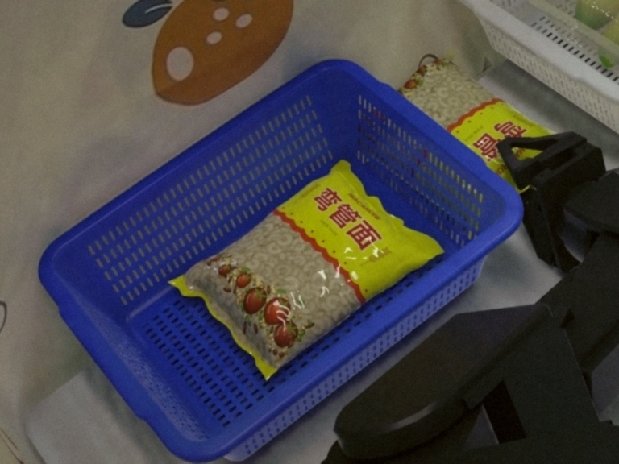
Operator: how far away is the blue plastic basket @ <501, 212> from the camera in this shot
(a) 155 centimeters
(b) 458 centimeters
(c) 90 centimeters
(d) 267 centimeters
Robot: (c)
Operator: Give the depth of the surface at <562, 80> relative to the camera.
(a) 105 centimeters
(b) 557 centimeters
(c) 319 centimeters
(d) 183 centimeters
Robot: (a)
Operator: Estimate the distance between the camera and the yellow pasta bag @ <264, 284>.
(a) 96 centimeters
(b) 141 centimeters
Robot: (a)
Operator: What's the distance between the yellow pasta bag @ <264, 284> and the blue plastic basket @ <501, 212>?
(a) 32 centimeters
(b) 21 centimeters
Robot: (b)
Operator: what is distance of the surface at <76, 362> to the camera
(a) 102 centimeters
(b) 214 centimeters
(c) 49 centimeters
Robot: (a)
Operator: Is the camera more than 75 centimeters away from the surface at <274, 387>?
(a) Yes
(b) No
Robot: (a)
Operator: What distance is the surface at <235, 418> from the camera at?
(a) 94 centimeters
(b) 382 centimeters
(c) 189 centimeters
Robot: (a)
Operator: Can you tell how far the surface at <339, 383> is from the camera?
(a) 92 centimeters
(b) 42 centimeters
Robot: (a)
